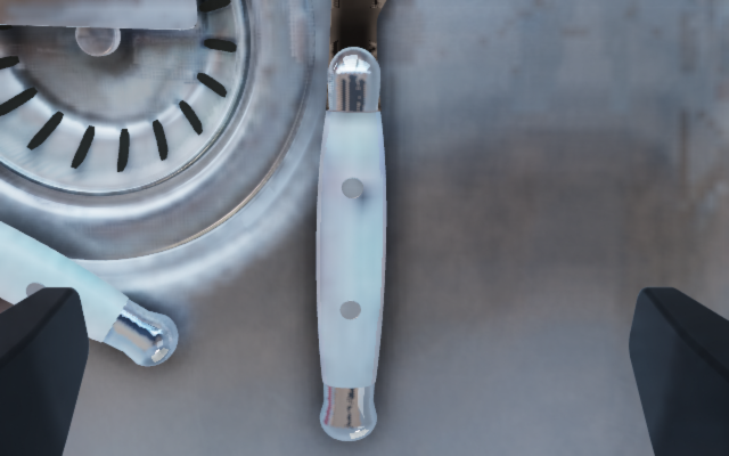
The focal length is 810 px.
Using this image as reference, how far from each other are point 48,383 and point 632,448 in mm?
167

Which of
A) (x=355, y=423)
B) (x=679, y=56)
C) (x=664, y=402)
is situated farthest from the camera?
(x=355, y=423)

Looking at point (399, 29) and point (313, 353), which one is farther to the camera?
point (313, 353)

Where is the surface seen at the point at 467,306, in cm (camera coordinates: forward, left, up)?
(20.9, -2.7, -2.0)

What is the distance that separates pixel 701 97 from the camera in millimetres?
187

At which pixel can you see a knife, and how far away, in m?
(343, 244), 0.195 m

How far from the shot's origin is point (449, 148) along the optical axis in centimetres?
19.9

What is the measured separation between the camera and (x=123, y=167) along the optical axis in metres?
0.220

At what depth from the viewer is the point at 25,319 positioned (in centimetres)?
9.3

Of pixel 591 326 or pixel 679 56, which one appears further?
pixel 591 326

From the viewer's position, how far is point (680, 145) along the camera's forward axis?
19.1 cm

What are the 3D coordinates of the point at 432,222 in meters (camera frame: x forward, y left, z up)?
(0.204, -0.017, 0.001)

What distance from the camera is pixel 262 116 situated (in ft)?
0.665

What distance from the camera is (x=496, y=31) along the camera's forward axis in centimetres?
19.0

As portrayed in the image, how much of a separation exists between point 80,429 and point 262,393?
5.0cm

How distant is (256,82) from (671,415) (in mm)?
138

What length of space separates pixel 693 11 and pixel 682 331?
0.385ft

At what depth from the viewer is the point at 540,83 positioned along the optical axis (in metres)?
0.193
